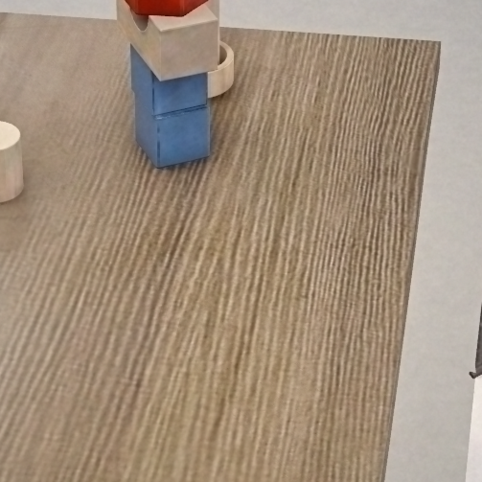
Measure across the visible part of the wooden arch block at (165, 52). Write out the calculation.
Real size ≈ 3.0 cm
Endpoints: (165, 80), (167, 16)
Size in pixels = sqrt((167 - 165)^2 + (80 - 16)^2) = 64 px
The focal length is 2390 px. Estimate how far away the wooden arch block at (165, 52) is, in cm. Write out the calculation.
Distance from the camera = focal length * real size / size in pixels = 2390 * 3.0 / 64 = 112.0 cm
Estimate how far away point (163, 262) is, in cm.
110.4
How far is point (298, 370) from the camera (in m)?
1.035
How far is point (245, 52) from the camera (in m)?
1.269
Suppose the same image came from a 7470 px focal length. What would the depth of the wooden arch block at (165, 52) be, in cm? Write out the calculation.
Distance from the camera = focal length * real size / size in pixels = 7470 * 3.0 / 64 = 350.2 cm
